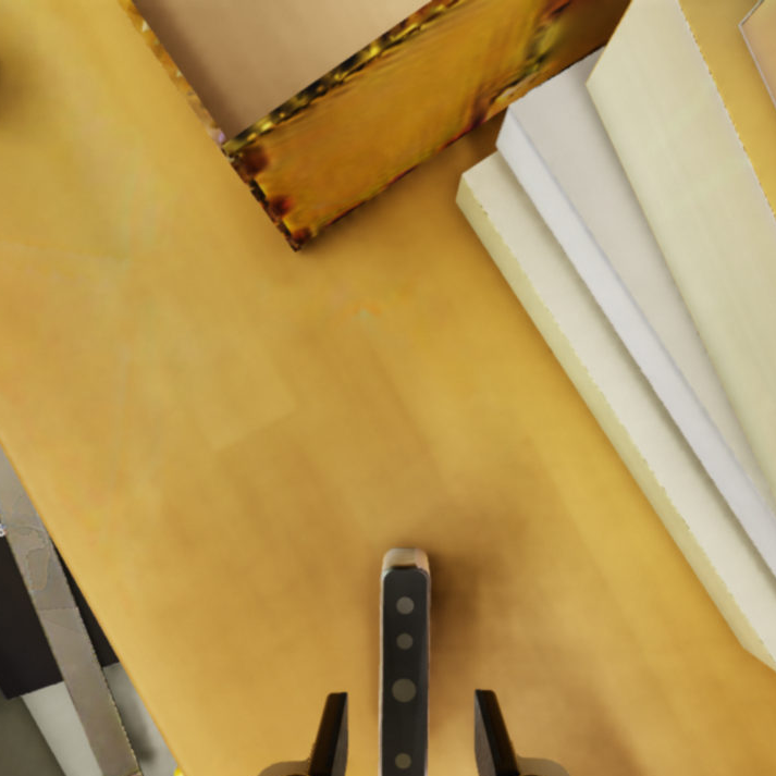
1. sideways + vertical offset from gripper axis to the spot at pixel (53, 759)
A. left 10.1 in, up 6.3 in
B. left 10.1 in, down 6.3 in
C. right 10.1 in, up 6.3 in
D. right 10.1 in, down 6.3 in
B
2. Report the horizontal and vertical correction that brings the gripper in line with the spot at pixel (521, 271).
A. right 1.5 in, up 5.7 in
B. left 1.5 in, down 5.7 in
C. left 1.5 in, up 5.7 in
D. right 1.5 in, down 5.7 in
A
3. Determine if the spot at pixel (10, 577) is positioned left of the end effector.
A. Yes
B. No
A
4. How far should I advance the hand so its fingertips are level with the spot at pixel (10, 577)?
A. 4.6 in
B. 6.7 in
B
5. How far forward, along the gripper's axis, is the spot at pixel (521, 271) from the tips of the jaws?
A. 0.4 in
B. 0.2 in
C. 0.8 in
D. 1.6 in
C
